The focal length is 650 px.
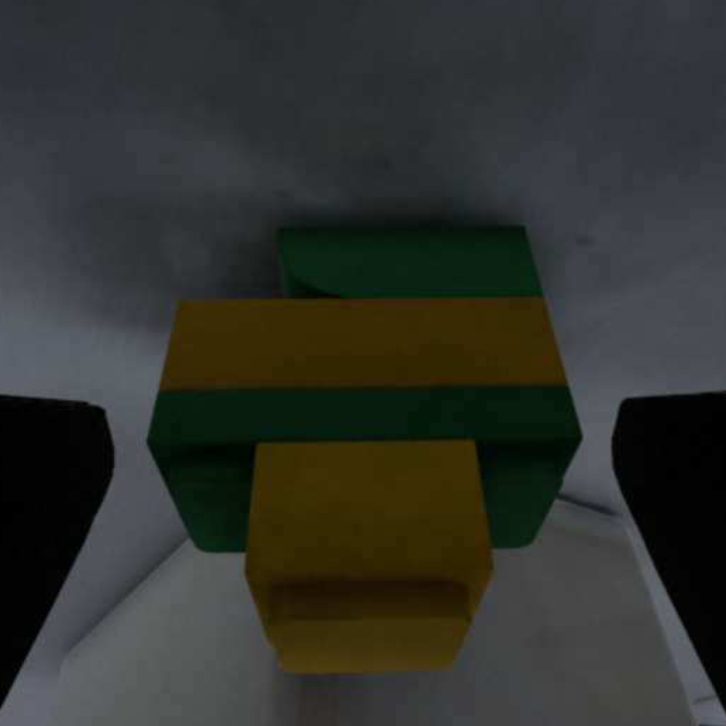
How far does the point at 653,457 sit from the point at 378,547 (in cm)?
4.0

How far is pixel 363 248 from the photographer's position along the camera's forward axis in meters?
0.121

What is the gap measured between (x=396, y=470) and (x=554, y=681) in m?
0.108

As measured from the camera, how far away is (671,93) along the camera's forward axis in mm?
105

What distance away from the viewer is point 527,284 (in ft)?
0.380

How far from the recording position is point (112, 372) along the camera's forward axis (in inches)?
6.30

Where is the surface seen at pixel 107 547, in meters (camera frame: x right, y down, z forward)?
(-0.094, 0.068, 0.243)

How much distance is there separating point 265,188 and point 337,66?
2.7cm

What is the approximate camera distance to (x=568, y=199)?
0.397 ft

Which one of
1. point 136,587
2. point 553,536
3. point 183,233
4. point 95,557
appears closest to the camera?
point 183,233

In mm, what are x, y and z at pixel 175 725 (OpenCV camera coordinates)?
(-49, 95, 176)

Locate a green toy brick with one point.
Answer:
[519,471]

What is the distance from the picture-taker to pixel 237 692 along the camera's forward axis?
0.151 m

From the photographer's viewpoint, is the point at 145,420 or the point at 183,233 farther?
the point at 145,420

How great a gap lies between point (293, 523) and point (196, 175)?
6.5 cm

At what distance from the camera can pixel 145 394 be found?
0.167 m

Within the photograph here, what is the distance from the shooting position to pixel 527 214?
0.406 ft

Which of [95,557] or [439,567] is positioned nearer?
[439,567]
